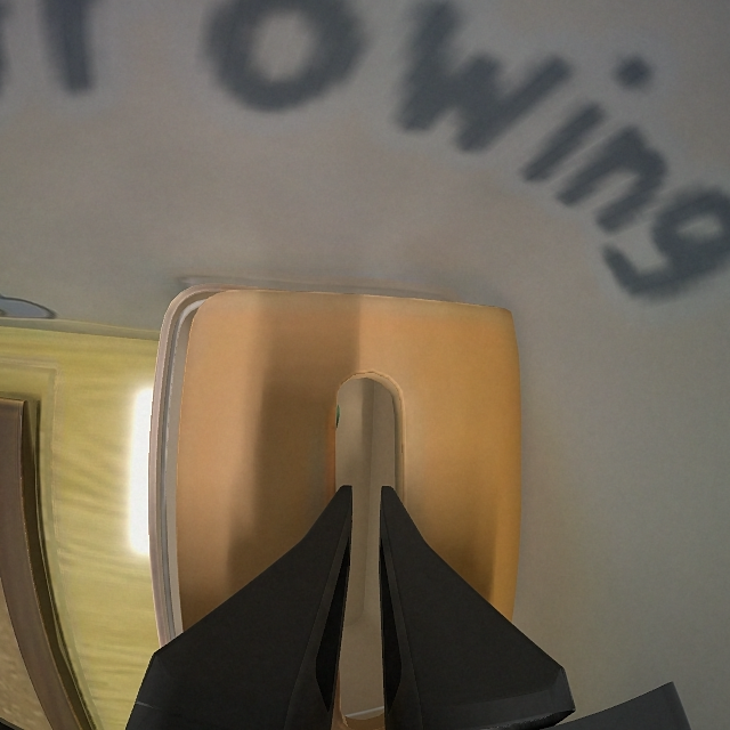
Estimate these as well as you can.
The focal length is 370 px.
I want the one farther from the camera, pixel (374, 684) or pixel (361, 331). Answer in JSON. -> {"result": "pixel (374, 684)"}
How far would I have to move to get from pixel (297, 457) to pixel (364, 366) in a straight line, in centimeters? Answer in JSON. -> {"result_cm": 3.3}
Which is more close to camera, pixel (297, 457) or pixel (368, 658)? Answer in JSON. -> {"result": "pixel (297, 457)"}
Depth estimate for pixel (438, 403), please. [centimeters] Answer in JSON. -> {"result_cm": 11.2}
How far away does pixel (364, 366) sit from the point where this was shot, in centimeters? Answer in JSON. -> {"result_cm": 10.9}
